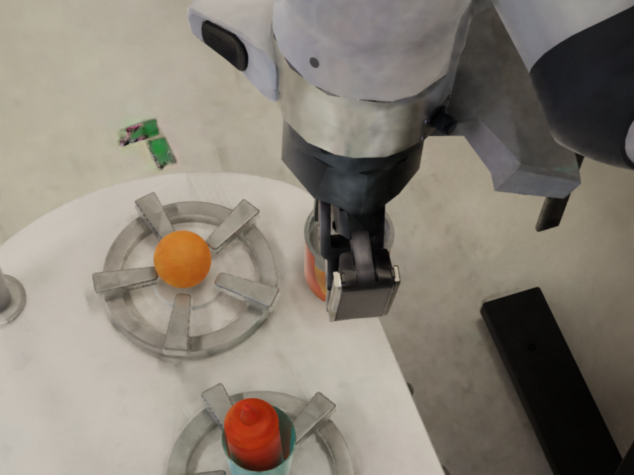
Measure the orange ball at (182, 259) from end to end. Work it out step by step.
Actual size ~ 4.2 cm
Endpoints: (182, 230), (182, 288)
Size in pixels = 288 - 230 = 58 px
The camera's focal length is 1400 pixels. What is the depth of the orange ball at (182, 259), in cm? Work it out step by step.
Depth = focal length * actual size / size in pixels = 1400 * 4.2 / 58 = 101.4 cm
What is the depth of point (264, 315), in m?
1.04
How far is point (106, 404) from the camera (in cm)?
100.5
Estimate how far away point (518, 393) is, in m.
1.49
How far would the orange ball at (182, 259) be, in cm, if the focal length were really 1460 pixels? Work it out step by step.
Depth = focal length * actual size / size in pixels = 1460 * 4.2 / 58 = 105.7 cm
